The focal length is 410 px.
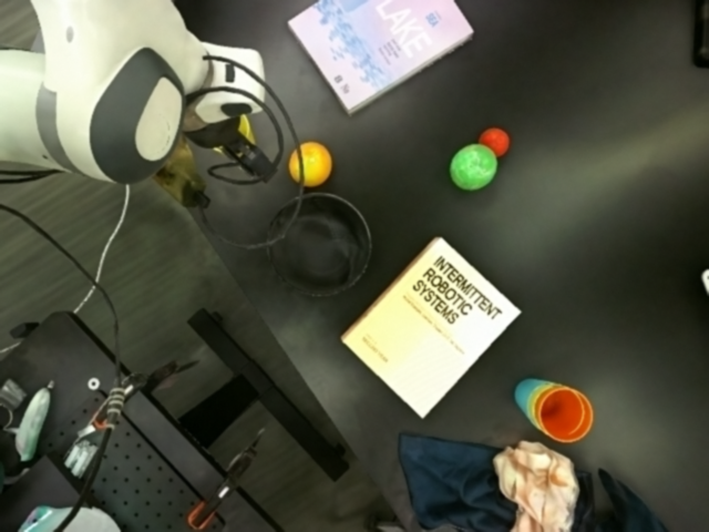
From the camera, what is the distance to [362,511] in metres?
1.41

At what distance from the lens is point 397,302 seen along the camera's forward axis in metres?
0.69

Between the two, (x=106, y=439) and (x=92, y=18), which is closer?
(x=92, y=18)

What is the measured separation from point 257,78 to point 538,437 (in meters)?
0.71

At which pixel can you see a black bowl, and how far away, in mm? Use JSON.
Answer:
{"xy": [316, 242], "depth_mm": 704}

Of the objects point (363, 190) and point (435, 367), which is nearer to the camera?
point (435, 367)

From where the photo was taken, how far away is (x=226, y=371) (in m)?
1.45

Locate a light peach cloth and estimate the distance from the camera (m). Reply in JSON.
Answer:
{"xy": [545, 469], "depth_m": 0.638}

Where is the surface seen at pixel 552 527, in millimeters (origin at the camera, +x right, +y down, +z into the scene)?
(305, 403, 626)

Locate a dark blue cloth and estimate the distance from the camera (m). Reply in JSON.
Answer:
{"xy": [475, 497], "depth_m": 0.681}

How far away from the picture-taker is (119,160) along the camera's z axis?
326 mm

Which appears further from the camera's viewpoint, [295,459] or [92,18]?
[295,459]

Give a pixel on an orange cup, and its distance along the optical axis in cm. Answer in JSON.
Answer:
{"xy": [558, 416], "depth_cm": 65.9}

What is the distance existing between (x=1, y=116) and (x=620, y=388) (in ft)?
2.99

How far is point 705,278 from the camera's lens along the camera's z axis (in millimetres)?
694

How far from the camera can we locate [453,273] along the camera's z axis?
2.276 feet

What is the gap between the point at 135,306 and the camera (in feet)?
4.84

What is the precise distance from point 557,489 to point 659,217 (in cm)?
50.5

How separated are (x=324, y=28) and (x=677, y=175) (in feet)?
2.30

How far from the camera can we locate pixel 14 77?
316 millimetres

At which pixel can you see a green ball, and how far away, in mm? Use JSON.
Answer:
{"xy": [465, 163], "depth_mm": 678}

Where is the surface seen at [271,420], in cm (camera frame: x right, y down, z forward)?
(-29.3, 54.9, 144.0)
